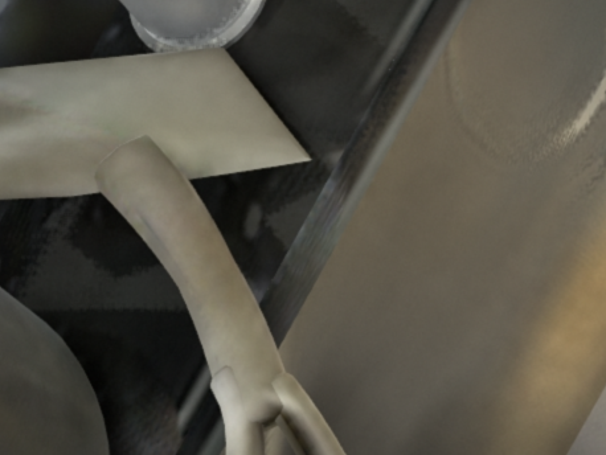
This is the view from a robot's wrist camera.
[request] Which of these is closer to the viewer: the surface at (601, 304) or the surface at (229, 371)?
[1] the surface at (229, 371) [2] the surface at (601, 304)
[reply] [1] the surface at (229, 371)
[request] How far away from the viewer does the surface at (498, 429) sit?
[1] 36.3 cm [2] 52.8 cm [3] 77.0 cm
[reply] [1] 36.3 cm
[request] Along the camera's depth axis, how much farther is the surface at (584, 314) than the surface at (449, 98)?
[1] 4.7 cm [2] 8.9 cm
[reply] [2] 8.9 cm
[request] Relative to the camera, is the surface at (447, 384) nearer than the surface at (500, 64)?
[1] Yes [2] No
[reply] [2] No
